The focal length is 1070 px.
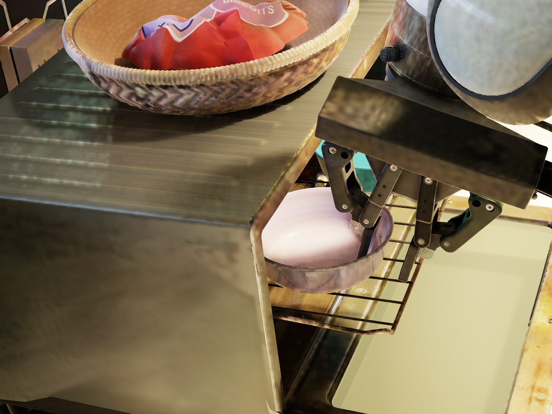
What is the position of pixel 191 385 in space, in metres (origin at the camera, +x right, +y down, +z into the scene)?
(-0.066, 0.140, 0.833)

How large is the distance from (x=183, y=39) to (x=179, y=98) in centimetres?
6.8

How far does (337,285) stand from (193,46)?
22.8cm

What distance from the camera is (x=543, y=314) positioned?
2.958 feet

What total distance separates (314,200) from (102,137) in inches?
7.08

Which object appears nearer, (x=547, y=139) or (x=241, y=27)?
(x=241, y=27)

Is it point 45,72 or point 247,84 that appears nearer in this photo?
point 247,84

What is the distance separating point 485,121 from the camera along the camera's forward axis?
660 mm

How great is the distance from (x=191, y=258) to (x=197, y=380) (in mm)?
119

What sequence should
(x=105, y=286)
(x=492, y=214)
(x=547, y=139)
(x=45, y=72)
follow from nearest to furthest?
(x=492, y=214) < (x=105, y=286) < (x=45, y=72) < (x=547, y=139)

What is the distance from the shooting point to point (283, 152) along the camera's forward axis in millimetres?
799

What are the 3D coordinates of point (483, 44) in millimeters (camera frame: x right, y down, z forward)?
(102, -80, 525)

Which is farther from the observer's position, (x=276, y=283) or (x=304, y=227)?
(x=304, y=227)

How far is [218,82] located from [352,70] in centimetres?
14.7

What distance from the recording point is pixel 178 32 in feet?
2.85

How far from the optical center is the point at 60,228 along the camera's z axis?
78.9cm

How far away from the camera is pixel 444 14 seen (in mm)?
539

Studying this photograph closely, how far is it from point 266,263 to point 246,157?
0.08 metres

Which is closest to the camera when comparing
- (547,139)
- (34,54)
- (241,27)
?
(241,27)

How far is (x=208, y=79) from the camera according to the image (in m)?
0.80

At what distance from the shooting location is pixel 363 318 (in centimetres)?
91.6

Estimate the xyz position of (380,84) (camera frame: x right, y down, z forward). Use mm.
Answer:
(65, -77, 671)

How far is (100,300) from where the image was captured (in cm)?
81.7
